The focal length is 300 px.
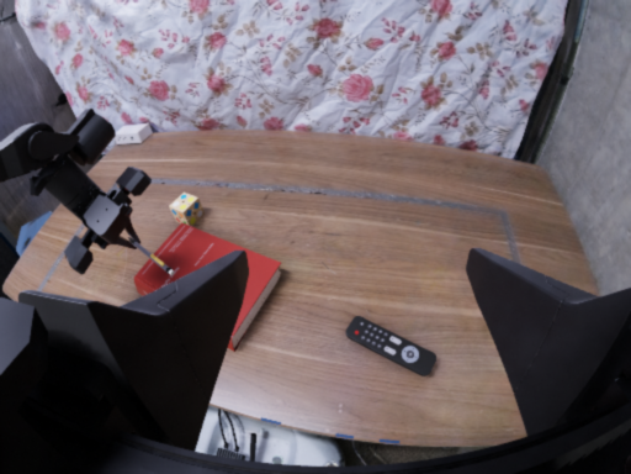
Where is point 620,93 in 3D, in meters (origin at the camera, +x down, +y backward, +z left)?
(-0.310, -0.342, -0.658)

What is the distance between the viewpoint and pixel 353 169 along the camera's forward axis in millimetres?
703

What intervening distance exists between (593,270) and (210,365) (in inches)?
30.20

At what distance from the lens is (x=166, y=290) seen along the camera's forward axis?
2.85 inches

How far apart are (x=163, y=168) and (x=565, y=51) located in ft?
3.994

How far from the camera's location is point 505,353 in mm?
79

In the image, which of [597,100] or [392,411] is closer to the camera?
[392,411]

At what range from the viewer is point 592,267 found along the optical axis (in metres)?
0.471

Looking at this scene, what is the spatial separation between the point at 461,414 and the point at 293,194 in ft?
1.749

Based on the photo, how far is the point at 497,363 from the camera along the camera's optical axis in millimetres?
379

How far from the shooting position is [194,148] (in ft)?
2.687

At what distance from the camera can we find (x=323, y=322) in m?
0.452

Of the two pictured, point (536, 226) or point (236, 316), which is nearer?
point (236, 316)

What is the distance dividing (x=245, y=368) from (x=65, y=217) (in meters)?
0.726

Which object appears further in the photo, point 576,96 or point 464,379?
point 576,96

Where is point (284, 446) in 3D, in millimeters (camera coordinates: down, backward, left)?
(618, -728, 93)

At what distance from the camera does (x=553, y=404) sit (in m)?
0.053
